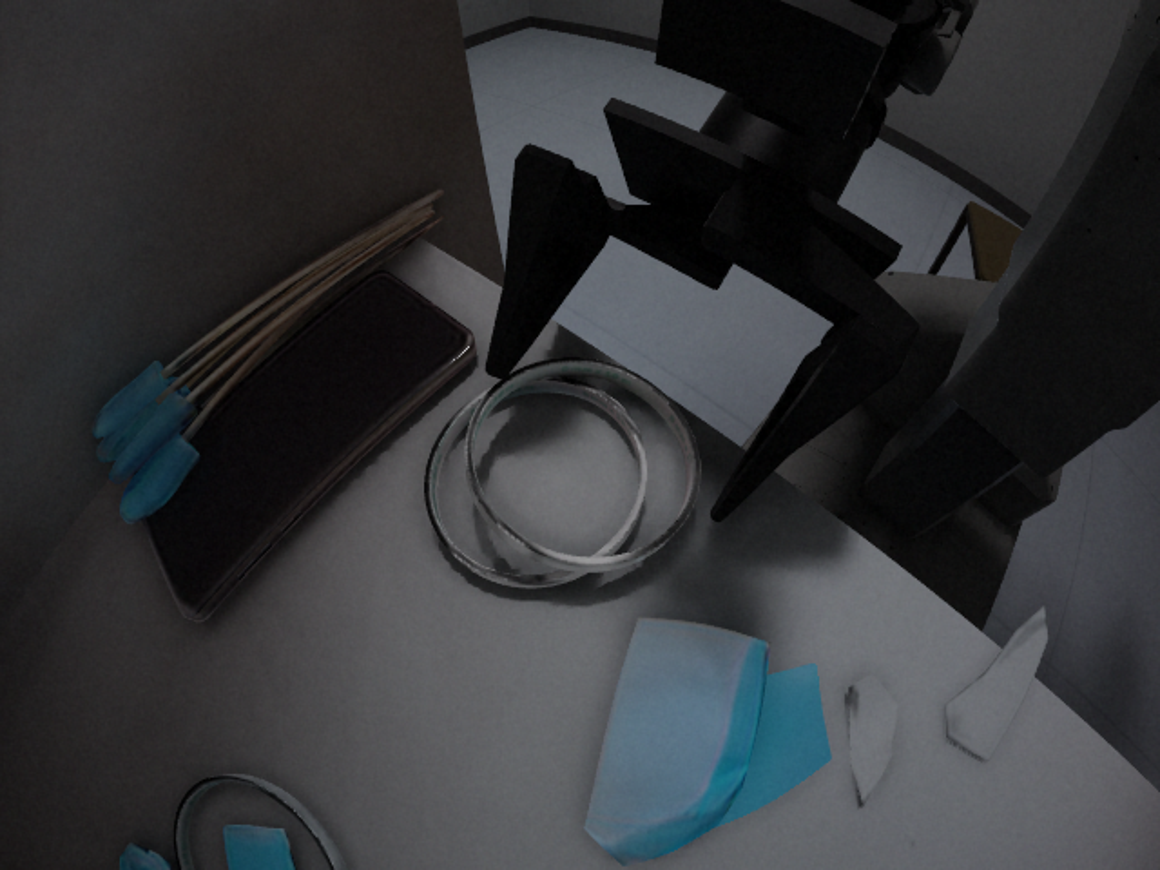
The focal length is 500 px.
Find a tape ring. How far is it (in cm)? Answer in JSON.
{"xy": [622, 379], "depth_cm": 19.8}
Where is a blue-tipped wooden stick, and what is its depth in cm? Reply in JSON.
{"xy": [113, 417], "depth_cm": 16.4}
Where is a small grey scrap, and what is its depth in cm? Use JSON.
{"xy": [872, 747], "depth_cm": 13.1}
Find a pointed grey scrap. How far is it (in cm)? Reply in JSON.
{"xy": [988, 698], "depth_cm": 13.2}
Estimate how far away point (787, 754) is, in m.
0.133
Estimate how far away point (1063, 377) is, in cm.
30.9
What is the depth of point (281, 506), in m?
0.172
